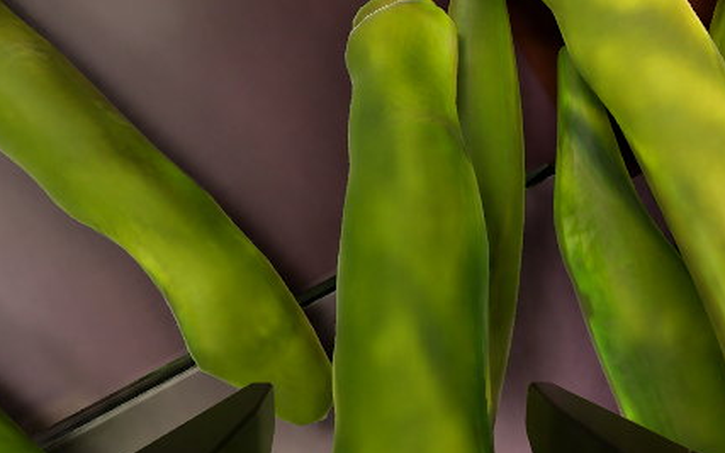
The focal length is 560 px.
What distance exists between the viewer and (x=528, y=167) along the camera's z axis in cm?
15.8

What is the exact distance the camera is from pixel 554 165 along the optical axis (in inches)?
6.24

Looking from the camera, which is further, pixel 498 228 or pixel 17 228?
pixel 17 228

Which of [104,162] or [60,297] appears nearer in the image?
[104,162]

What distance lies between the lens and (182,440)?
0.079 metres

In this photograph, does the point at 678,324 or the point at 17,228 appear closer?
the point at 678,324

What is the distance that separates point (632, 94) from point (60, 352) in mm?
157

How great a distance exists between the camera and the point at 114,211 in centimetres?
13.3

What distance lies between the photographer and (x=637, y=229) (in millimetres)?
133

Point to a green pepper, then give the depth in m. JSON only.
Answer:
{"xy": [428, 190], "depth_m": 0.095}

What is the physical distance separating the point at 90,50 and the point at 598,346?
15.9cm

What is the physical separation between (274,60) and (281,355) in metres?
0.084

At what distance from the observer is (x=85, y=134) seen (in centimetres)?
13.2

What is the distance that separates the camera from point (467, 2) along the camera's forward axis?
14.6 cm

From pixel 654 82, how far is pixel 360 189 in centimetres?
7.4

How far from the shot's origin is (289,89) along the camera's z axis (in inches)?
6.33

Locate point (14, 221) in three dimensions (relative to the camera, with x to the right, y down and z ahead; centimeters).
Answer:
(-9.3, -0.1, 15.6)

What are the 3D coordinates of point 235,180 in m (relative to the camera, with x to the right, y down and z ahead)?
(-0.035, -0.013, 0.157)
